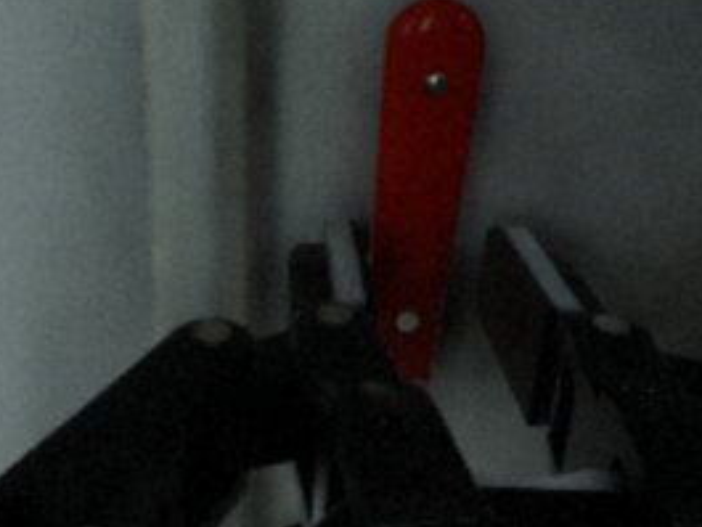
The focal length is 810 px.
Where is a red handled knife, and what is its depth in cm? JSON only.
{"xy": [425, 99], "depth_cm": 15.3}
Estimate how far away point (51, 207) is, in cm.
17.6
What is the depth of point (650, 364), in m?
0.113
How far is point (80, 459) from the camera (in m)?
0.091
